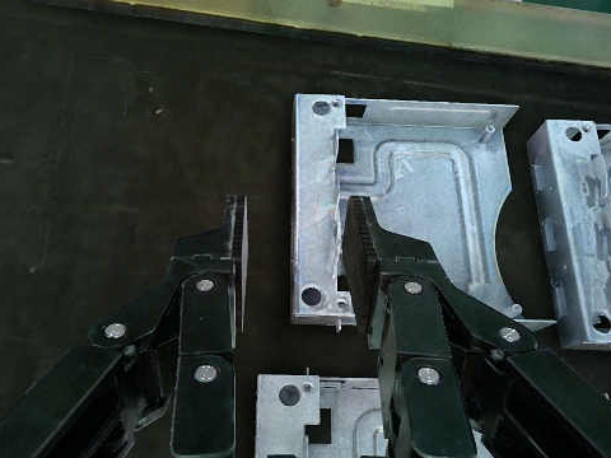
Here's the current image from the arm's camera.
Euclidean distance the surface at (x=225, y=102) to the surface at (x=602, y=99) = 20.9 centimetres
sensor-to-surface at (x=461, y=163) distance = 29.1 centimetres
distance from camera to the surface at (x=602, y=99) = 32.0 centimetres
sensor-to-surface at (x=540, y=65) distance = 32.0 centimetres
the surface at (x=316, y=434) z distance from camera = 23.7 centimetres
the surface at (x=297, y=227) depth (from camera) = 24.7 centimetres
